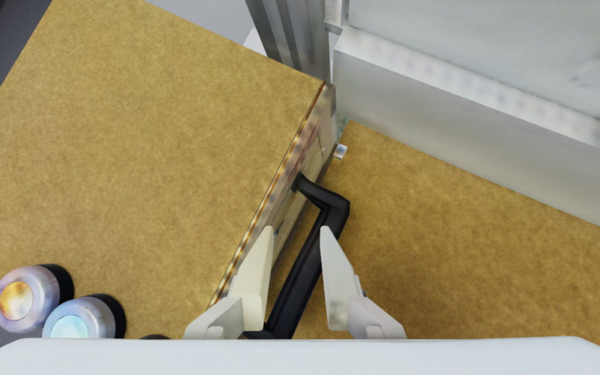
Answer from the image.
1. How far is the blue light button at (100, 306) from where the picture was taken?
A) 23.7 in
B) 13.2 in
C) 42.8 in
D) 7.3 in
B) 13.2 in
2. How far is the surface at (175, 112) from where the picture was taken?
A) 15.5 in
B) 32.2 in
A) 15.5 in
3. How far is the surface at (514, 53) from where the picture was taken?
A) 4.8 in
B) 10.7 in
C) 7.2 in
B) 10.7 in
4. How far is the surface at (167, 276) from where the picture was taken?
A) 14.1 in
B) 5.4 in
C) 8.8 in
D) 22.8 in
A) 14.1 in
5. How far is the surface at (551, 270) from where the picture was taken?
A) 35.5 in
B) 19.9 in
B) 19.9 in
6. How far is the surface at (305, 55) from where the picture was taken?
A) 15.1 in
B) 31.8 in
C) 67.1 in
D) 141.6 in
A) 15.1 in
